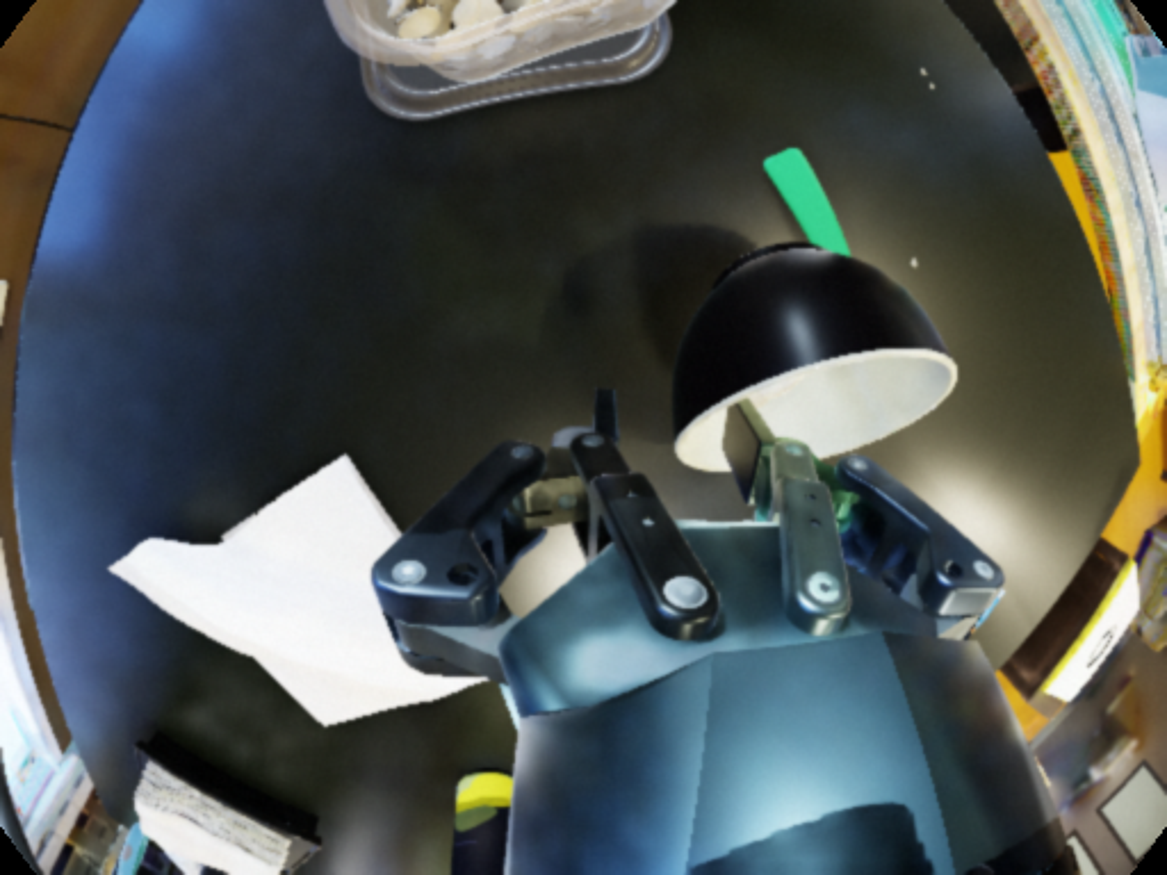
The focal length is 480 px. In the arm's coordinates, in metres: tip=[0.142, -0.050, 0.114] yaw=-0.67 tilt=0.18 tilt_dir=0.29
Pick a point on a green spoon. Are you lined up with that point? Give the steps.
Green spoon: at (789, 162)
Where the gripper would land: (642, 380)
Gap right in the image ≈ 0.062 m
Gap up in the image ≈ 0.109 m
Image right, in the arm's axes = (cos(yaw), sin(yaw)) = (cos(-0.67), sin(-0.67)) = (0.784, -0.621)
Image up, in the arm's axes = (-sin(yaw), cos(yaw)) = (0.621, 0.784)
Move = gap right * image right + gap up * image up = 0.062 * (0.784, -0.621) + 0.109 * (0.621, 0.784) = (0.116, 0.047) m
New position = tip + move = (0.142, -0.050) + (0.116, 0.047) = (0.258, -0.003) m
Distance to move = sqrt(0.116^2 + 0.047^2) = 0.125 m
Lined up (within 0.02 m)? 0.125 >= 0.02, so no
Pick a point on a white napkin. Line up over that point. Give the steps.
White napkin: at (313, 573)
Where the gripper would land: (642, 380)
Gap right in the image ≈ -0.173 m
Gap up in the image ≈ -0.109 m
Image right, in the arm's axes = (cos(yaw), sin(yaw)) = (cos(-0.67), sin(-0.67)) = (0.784, -0.621)
Image up, in the arm's axes = (-sin(yaw), cos(yaw)) = (0.621, 0.784)
Move = gap right * image right + gap up * image up = -0.173 * (0.784, -0.621) + (-0.109) * (0.621, 0.784) = (-0.203, 0.022) m
New position = tip + move = (0.142, -0.050) + (-0.203, 0.022) = (-0.061, -0.028) m
Distance to move = sqrt((-0.203)^2 + 0.022^2) = 0.204 m
Lined up already (within 0.02 m)? 0.204 >= 0.02, so no
